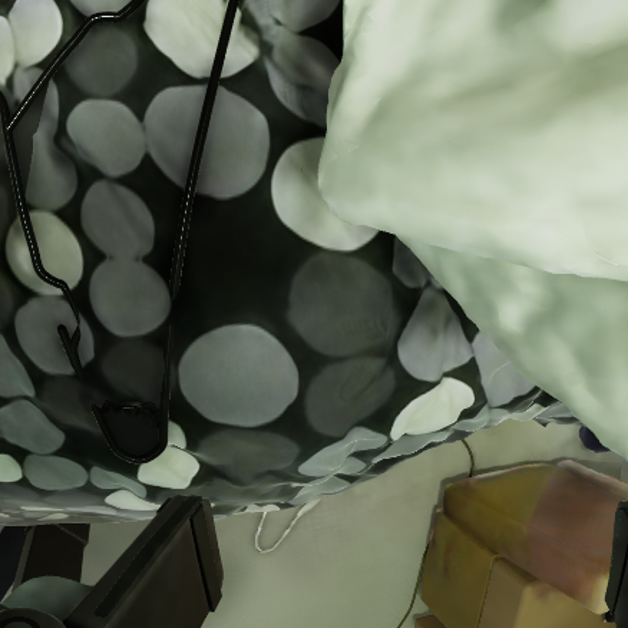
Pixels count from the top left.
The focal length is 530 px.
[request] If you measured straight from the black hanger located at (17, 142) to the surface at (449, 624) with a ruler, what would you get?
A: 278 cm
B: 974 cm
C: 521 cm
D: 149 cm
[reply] D
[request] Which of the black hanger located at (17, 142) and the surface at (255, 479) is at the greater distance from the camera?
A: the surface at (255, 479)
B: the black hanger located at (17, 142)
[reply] A
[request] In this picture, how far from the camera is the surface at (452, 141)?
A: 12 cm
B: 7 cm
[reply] A
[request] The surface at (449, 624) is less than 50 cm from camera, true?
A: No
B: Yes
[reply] A
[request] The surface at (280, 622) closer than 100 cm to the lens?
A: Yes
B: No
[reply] B
